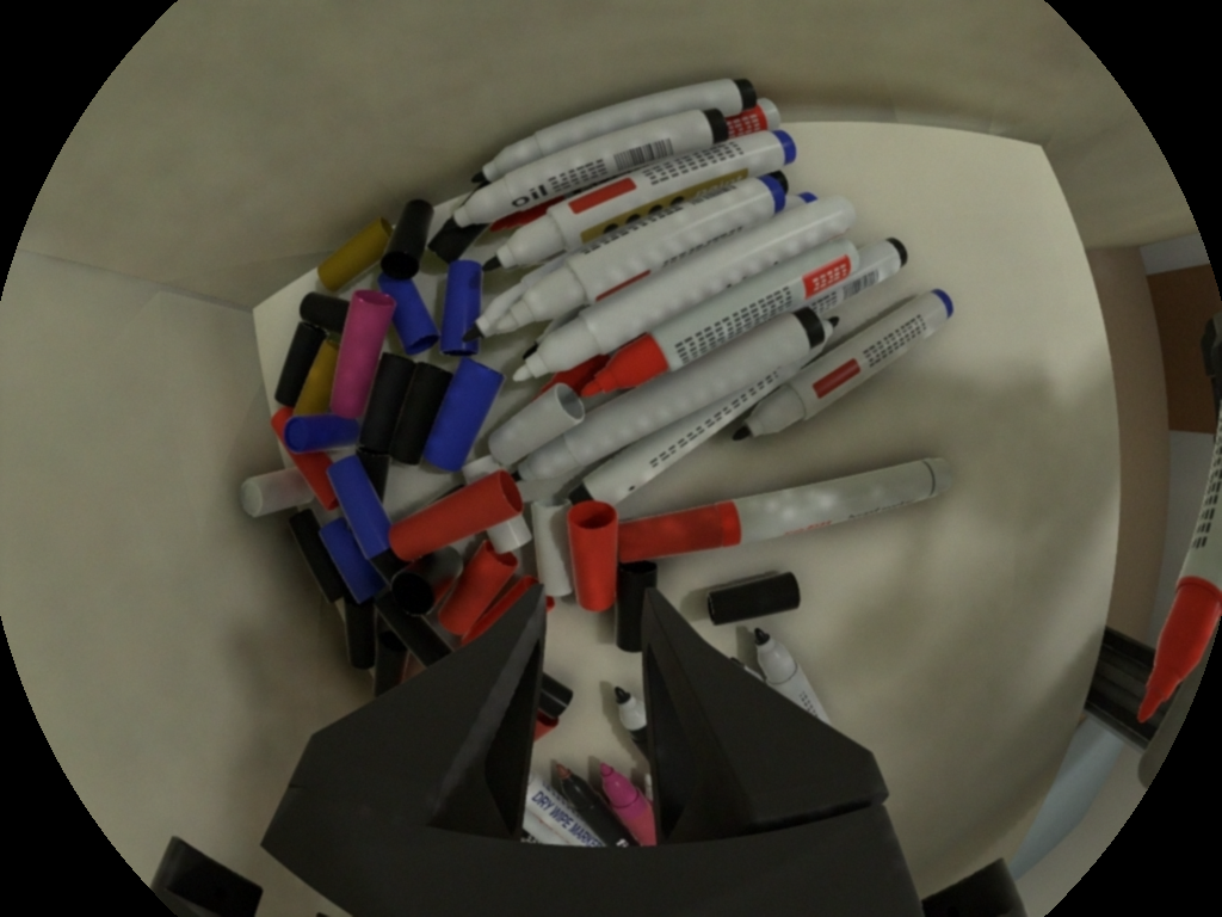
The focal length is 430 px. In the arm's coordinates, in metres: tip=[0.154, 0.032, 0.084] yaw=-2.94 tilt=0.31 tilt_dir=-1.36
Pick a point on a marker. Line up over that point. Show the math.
Marker: at (753, 354)
Going straight down, the gripper lands at: (596, 560)
Offset right in the image ~ 0.051 m
Offset up in the image ~ 0.073 m
Image right, in the arm's axes = (cos(yaw), sin(yaw)) = (cos(-2.94), sin(-2.94)) = (-0.980, -0.200)
Image up, in the arm's axes = (-sin(yaw), cos(yaw)) = (0.200, -0.980)
Move = offset right * image right + offset up * image up = 0.051 * (-0.980, -0.200) + 0.073 * (0.200, -0.980) = (-0.035, -0.082) m
Goal = tip + move = (0.154, 0.032) + (-0.035, -0.082) = (0.119, -0.050) m
Distance to move = sqrt((-0.035)**2 + (-0.082)**2) = 0.089 m
Lined up before moving (within 0.02 m)? 0.089 >= 0.02, so no
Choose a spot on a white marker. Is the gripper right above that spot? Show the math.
White marker: at (862, 355)
Going straight down, the gripper lands at: (596, 560)
Offset right in the image ~ 0.103 m
Offset up in the image ~ 0.080 m
Image right, in the arm's axes = (cos(yaw), sin(yaw)) = (cos(-2.94), sin(-2.94)) = (-0.980, -0.200)
Image up, in the arm's axes = (-sin(yaw), cos(yaw)) = (0.200, -0.980)
Move = offset right * image right + offset up * image up = 0.103 * (-0.980, -0.200) + 0.080 * (0.200, -0.980) = (-0.085, -0.099) m
Goal = tip + move = (0.154, 0.032) + (-0.085, -0.099) = (0.069, -0.067) m
Distance to move = sqrt((-0.085)**2 + (-0.099)**2) = 0.130 m
Lined up (within 0.02 m)? 0.130 >= 0.02, so no
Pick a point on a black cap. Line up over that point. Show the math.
Black cap: at (727, 609)
Going straight down, the gripper lands at: (596, 560)
Offset right in the image ~ 0.053 m
Offset up in the image ~ -0.024 m
Image right, in the arm's axes = (cos(yaw), sin(yaw)) = (cos(-2.94), sin(-2.94)) = (-0.980, -0.200)
Image up, in the arm's axes = (-sin(yaw), cos(yaw)) = (0.200, -0.980)
Move = offset right * image right + offset up * image up = 0.053 * (-0.980, -0.200) + (-0.024) * (0.200, -0.980) = (-0.057, 0.013) m
Goal = tip + move = (0.154, 0.032) + (-0.057, 0.013) = (0.097, 0.045) m
Distance to move = sqrt((-0.057)**2 + 0.013**2) = 0.058 m
Lined up before moving (within 0.02 m)? 0.058 >= 0.02, so no
